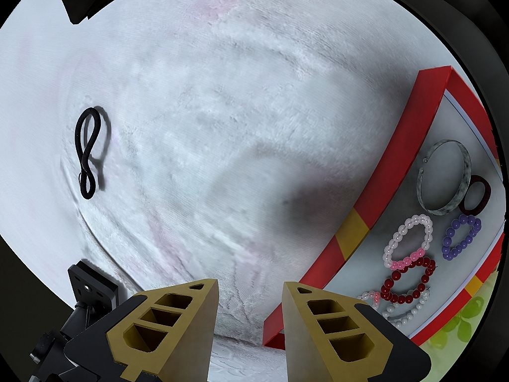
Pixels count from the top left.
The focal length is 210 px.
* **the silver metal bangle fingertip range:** 6.9 inches.
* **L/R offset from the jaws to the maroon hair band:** Right: 7.9 inches.
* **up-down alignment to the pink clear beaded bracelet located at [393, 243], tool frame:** Down: 0.5 inches.
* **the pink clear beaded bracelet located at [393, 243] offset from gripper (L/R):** Right: 4.4 inches.
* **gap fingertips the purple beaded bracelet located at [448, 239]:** 7.4 inches.
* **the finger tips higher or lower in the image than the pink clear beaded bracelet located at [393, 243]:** Lower.
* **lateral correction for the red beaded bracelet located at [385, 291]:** Right.
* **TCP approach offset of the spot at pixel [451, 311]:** 1.3 inches.
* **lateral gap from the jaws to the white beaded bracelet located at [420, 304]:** Right: 8.1 inches.
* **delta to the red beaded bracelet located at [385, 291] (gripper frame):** Right: 4.9 inches / down: 2.7 inches / forward: 1.8 inches.
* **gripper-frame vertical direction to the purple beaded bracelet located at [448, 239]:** Down.
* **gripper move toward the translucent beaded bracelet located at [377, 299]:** Right: 4.9 inches / down: 3.3 inches / forward: 2.0 inches.
